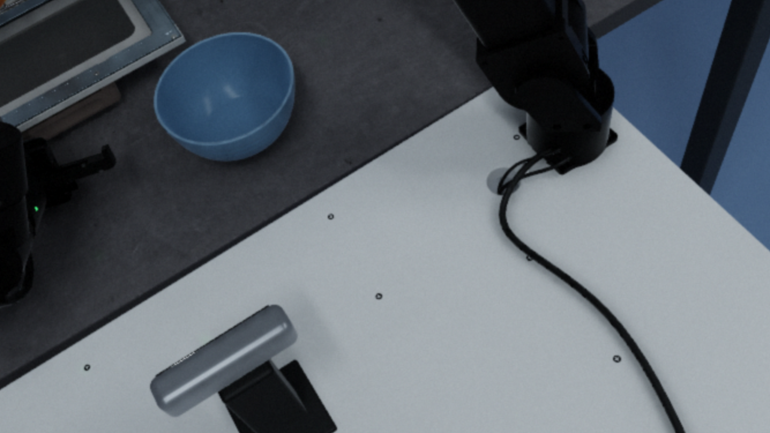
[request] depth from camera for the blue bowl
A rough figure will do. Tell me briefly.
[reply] About 72 centimetres.
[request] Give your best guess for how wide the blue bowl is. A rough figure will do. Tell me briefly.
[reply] Around 12 centimetres, I'd say.
